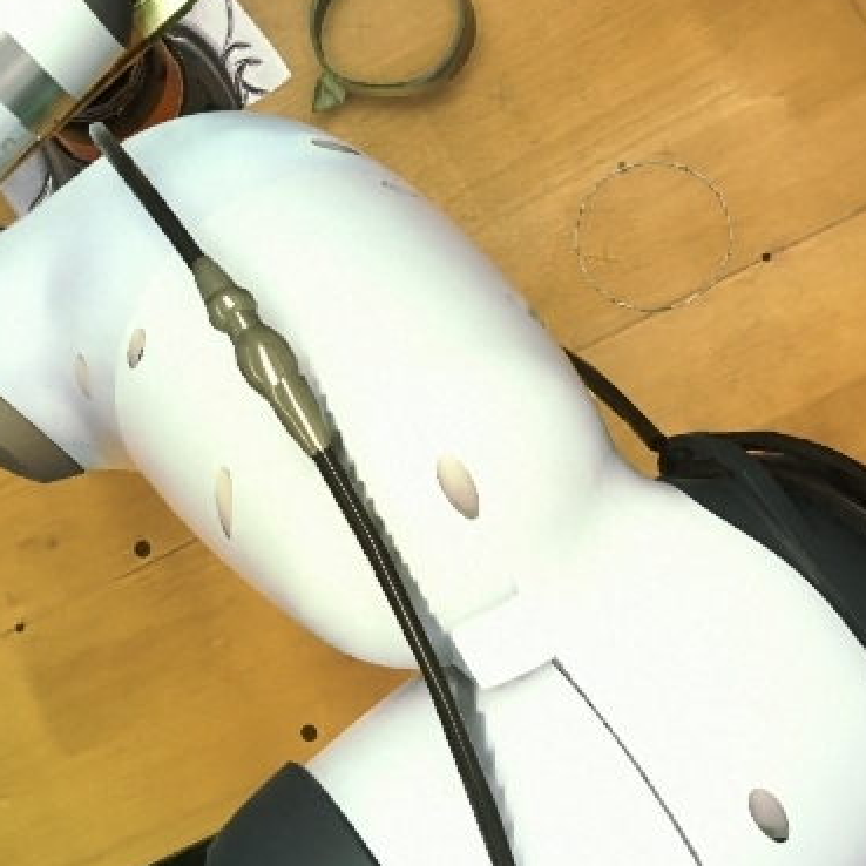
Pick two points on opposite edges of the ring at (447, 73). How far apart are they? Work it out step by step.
Actual span ≈ 8.6 cm
Opposite edges: (310, 33), (471, 6)
Span in the image = √((471 − 310)² + (33 − 6)²) = 163 px
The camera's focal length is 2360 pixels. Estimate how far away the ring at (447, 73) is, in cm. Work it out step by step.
Distance from the camera = focal length × actual span / span in the image = 2360 × 8.6 / 163 = 124.5 cm
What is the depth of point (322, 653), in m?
1.224
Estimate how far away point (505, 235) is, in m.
1.235
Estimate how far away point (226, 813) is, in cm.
122.2
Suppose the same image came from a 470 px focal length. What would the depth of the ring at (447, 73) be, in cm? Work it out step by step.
Distance from the camera = focal length × actual span / span in the image = 470 × 8.6 / 163 = 24.8 cm
